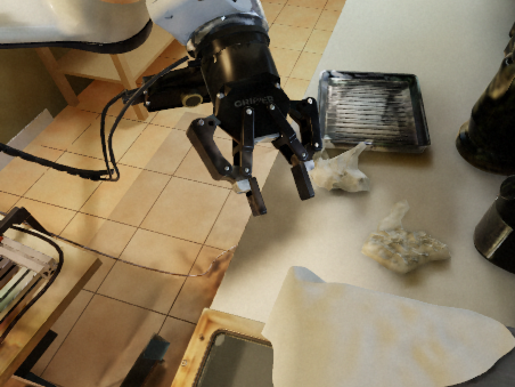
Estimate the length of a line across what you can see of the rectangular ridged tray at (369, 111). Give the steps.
Actual size ~ 21.5 cm
Edges: (325, 109), (413, 113)
Apparent size = sqrt((413 - 325)**2 + (113 - 109)**2) = 88 px
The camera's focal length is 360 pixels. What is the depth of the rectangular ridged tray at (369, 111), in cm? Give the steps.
Depth = focal length * actual size / apparent size = 360 * 21.5 / 88 = 88.0 cm
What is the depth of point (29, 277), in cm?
77.5
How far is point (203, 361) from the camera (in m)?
0.499
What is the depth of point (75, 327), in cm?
152.2
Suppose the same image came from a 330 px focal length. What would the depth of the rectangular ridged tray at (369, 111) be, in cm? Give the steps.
Depth = focal length * actual size / apparent size = 330 * 21.5 / 88 = 80.6 cm
